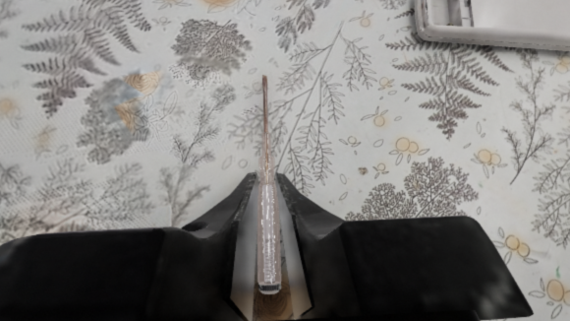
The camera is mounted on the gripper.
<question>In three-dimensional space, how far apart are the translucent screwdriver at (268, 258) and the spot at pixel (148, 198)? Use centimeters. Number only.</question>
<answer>9.8</answer>
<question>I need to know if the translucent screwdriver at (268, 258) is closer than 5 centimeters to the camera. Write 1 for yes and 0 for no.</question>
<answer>0</answer>
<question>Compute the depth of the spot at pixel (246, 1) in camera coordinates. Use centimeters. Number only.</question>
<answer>21.0</answer>
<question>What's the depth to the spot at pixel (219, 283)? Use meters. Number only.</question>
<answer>0.059</answer>
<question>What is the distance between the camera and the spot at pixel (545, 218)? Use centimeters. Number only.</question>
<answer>17.7</answer>
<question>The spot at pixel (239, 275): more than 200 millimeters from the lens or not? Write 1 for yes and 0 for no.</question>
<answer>0</answer>
